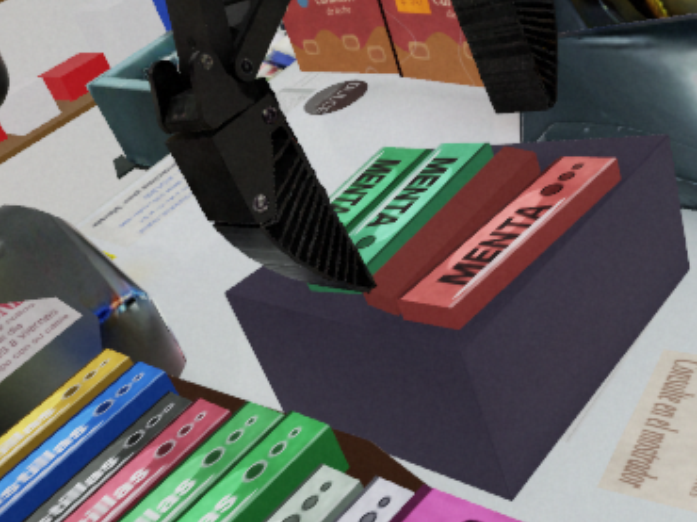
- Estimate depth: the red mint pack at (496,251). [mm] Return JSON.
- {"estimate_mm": 288}
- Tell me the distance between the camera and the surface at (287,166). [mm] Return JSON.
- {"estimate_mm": 256}
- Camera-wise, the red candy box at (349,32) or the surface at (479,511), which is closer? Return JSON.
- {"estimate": "surface at (479,511)"}
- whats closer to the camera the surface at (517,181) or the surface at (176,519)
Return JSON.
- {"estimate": "surface at (176,519)"}
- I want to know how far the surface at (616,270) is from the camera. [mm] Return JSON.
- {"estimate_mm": 322}
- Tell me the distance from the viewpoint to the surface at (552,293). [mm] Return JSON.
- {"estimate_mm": 295}
